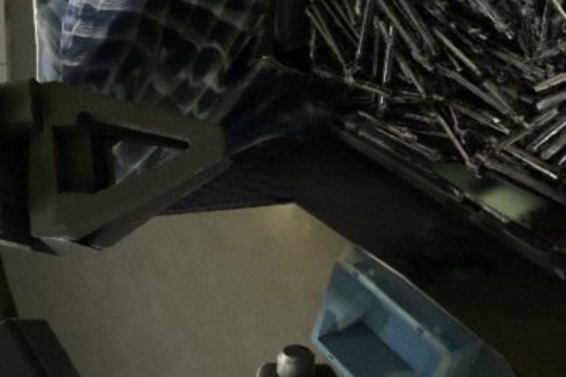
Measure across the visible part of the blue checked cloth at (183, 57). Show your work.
Physical span ≈ 25.2 cm
Edge pixels: (33, 12), (347, 107)
Span in pixels = sqrt((347 - 33)^2 + (107 - 12)^2) = 328 px
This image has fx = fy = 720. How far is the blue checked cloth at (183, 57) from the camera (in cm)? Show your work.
Distance from the camera = focal length * physical span / span in pixels = 720 * 25.2 / 328 = 55.3 cm
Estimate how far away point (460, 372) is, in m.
1.702
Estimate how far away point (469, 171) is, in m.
0.485
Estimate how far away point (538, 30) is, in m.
0.437
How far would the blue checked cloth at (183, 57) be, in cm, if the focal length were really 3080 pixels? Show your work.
Distance from the camera = focal length * physical span / span in pixels = 3080 * 25.2 / 328 = 236.6 cm
